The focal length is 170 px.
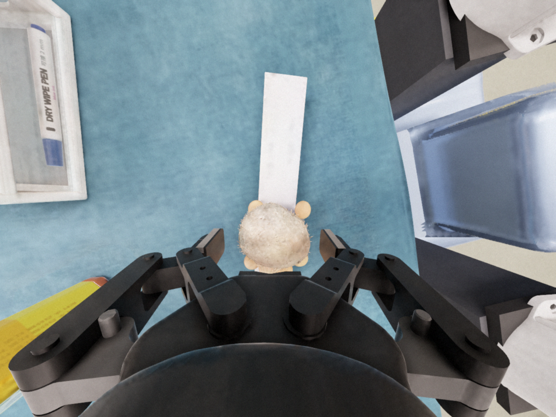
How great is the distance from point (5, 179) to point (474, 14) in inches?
19.65

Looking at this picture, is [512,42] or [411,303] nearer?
[411,303]

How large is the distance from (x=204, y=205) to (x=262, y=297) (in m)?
0.19

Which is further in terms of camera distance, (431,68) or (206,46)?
(431,68)

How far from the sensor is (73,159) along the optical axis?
0.21m

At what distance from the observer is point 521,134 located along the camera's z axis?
0.21 metres

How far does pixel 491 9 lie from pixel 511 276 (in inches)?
15.97

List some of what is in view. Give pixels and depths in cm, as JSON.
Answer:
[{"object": "beige plush keychain", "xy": [263, 233], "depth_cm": 14.2}]

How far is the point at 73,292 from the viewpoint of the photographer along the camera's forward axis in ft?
0.65

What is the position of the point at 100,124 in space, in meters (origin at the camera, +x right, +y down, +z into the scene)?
(-0.221, -0.105, 0.213)

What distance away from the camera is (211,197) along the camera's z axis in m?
0.23

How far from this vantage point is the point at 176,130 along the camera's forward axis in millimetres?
215

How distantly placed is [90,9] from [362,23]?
12.52 inches

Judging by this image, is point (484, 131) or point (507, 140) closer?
point (507, 140)

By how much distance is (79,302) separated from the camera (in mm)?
195

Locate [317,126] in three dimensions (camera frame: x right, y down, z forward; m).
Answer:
(0.050, -0.104, 0.216)

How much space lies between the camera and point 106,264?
0.24m

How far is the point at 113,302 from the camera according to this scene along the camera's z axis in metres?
0.06
